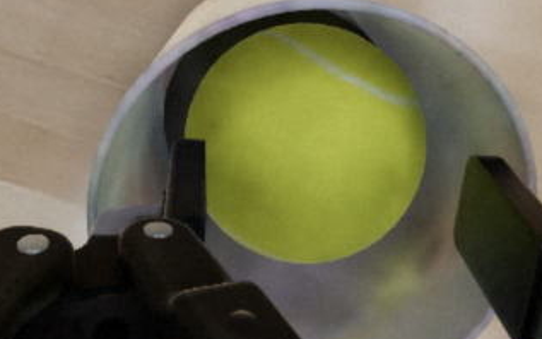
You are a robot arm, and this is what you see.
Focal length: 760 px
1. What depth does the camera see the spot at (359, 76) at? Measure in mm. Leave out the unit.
180
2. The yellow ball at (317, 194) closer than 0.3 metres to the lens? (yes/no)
Yes.
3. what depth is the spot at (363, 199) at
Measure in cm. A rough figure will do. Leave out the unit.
18
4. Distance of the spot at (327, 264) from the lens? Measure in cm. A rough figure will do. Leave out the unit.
24
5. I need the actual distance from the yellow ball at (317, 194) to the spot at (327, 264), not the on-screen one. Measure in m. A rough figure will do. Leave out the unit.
0.07
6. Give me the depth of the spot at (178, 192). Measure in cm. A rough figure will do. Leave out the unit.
13
